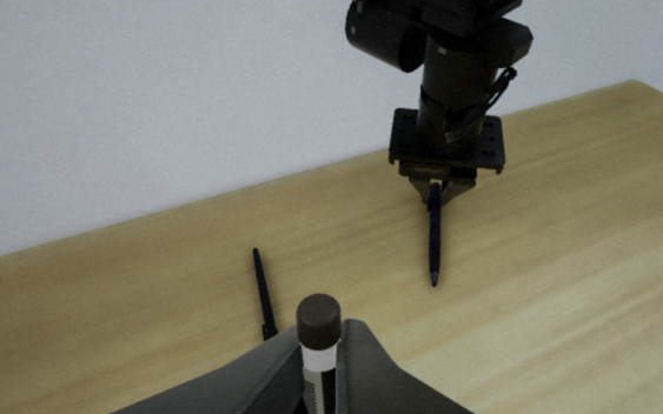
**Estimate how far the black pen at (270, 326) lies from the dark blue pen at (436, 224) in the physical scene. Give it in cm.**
roughly 18.6 centimeters

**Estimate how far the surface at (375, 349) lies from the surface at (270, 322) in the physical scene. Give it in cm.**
roughly 29.8 centimeters

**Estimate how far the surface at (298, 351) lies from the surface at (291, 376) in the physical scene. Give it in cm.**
roughly 0.6 centimeters

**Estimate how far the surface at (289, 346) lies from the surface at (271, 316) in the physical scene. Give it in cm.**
roughly 29.5 centimeters

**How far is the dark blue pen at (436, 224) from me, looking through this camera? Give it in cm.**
It's about 41.3 centimeters away.

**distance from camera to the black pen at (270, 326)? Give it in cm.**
Its depth is about 35.0 centimeters.

